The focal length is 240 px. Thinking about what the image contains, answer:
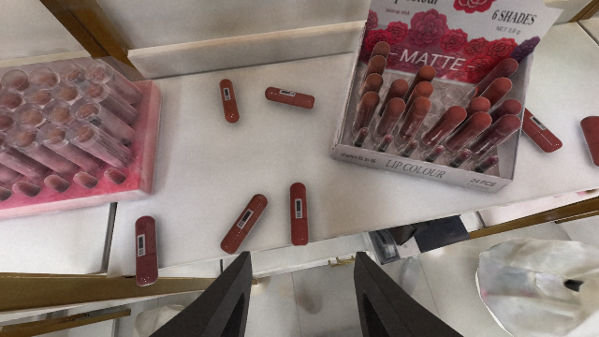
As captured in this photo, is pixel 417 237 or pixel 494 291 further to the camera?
pixel 494 291

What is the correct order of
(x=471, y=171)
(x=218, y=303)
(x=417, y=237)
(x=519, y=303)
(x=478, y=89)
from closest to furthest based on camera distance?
1. (x=218, y=303)
2. (x=471, y=171)
3. (x=478, y=89)
4. (x=417, y=237)
5. (x=519, y=303)

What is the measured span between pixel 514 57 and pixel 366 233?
1.754 feet

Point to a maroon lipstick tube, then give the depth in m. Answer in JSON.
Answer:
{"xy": [147, 263], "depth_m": 0.271}

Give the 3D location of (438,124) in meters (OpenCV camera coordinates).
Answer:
(0.172, -0.054, 0.301)

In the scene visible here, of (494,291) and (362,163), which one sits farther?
(494,291)

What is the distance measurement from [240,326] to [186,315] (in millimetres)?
31

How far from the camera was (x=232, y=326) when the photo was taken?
0.273 feet

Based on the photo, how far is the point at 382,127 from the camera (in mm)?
321

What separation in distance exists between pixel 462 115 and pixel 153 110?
411 millimetres

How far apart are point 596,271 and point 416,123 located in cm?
125.6

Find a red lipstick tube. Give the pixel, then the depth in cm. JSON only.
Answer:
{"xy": [532, 127], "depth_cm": 34.6}

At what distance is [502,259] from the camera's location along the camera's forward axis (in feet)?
3.586

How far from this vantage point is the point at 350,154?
0.326 metres

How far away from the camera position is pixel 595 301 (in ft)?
2.904

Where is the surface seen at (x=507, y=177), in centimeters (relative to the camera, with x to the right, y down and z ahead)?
(25.8, 1.1, 30.1)

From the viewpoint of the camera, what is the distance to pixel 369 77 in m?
0.303

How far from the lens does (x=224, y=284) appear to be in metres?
0.073

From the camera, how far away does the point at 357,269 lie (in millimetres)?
97
